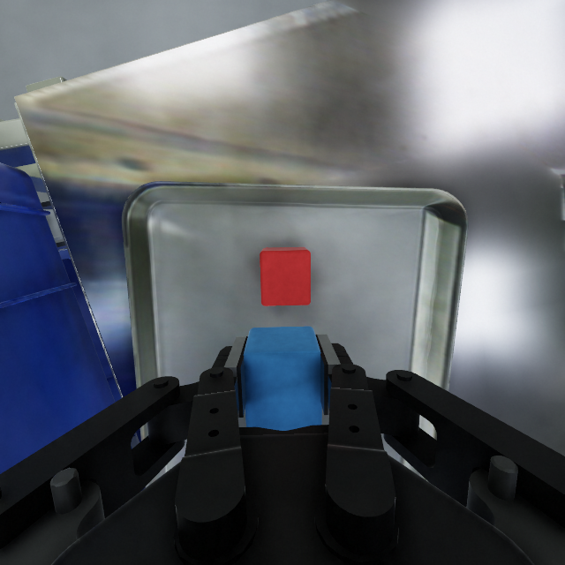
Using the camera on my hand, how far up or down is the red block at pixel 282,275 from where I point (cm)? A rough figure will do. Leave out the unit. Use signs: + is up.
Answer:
3
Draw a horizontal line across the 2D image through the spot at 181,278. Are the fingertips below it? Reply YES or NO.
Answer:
YES
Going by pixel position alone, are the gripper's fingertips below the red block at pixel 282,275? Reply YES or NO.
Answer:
YES
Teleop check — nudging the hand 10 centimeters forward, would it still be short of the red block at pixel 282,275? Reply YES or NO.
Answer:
NO
